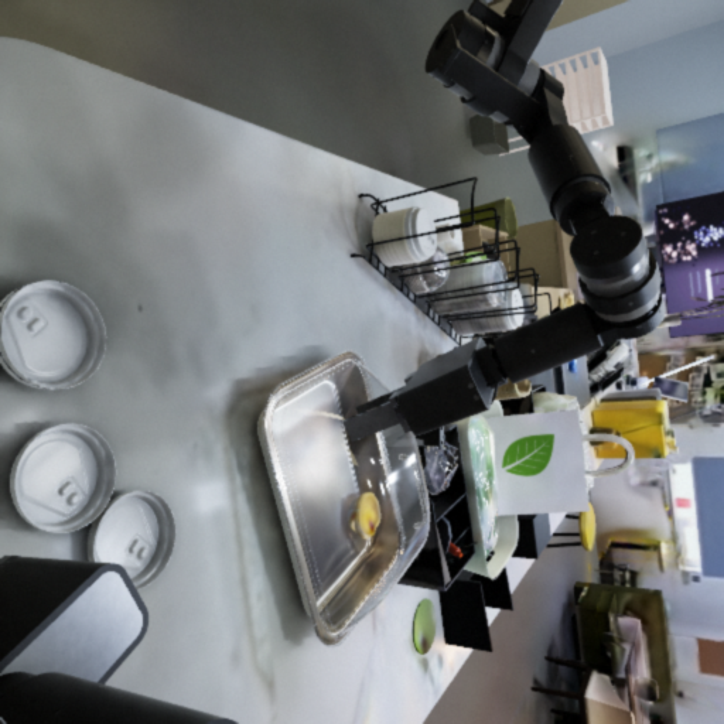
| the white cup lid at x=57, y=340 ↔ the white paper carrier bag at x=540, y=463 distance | 942 millimeters |
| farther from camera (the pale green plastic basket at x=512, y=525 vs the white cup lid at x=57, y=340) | the pale green plastic basket |
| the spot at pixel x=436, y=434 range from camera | 604 millimeters |
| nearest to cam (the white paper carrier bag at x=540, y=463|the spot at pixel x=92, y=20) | the white paper carrier bag at x=540, y=463 |
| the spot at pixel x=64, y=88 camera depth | 562 millimeters |
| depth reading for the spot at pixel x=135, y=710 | 190 millimeters |
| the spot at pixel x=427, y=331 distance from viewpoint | 1221 millimeters |
